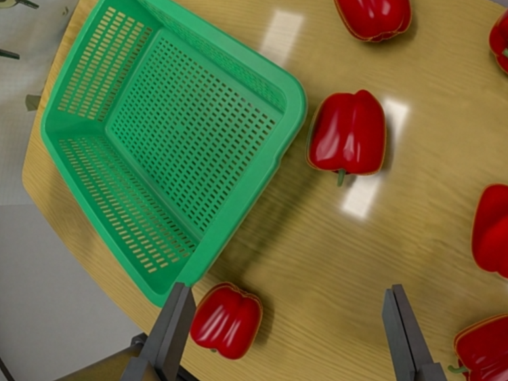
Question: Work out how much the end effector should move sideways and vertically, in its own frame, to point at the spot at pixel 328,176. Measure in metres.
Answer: right 0.034; down 0.049

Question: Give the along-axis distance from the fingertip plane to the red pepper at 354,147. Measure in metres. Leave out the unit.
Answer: 0.156

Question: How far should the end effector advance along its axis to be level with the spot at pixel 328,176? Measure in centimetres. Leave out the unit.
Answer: 21.8

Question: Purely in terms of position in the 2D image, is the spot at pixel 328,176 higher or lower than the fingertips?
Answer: Higher.

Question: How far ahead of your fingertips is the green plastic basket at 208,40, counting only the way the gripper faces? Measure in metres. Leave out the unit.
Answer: 0.206

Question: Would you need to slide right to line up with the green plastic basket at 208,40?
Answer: Nope.

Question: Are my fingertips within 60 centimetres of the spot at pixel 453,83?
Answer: Yep.

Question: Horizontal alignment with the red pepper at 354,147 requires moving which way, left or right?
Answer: right

